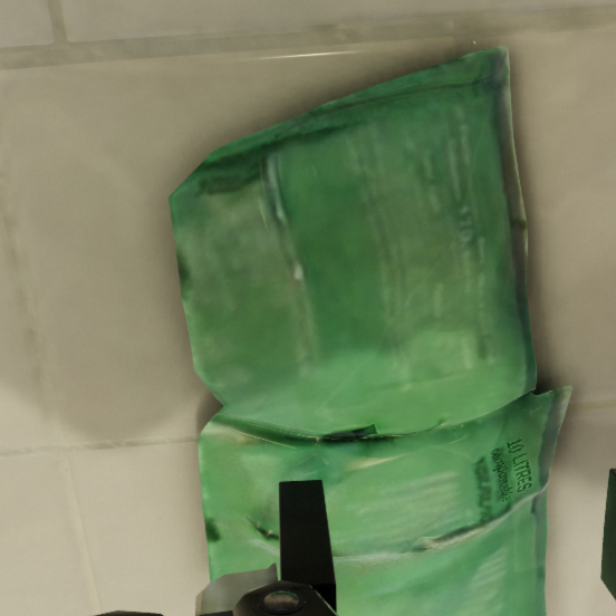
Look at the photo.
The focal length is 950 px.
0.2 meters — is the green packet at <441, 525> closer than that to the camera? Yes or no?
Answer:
no
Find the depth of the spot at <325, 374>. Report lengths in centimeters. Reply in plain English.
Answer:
The spot at <325, 374> has a depth from the camera of 23.1 centimeters.
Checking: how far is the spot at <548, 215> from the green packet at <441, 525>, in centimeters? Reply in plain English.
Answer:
Measured in 3D, the distance from the spot at <548, 215> to the green packet at <441, 525> is 8.7 centimeters.
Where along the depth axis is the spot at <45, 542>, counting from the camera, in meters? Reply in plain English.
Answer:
Measured from the camera, the spot at <45, 542> is 0.276 meters away.
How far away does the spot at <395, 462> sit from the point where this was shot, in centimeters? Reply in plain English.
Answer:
Seen from the camera, the spot at <395, 462> lies at a depth of 24.8 centimeters.
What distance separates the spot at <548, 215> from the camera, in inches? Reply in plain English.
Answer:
Seen from the camera, the spot at <548, 215> lies at a depth of 9.5 inches.
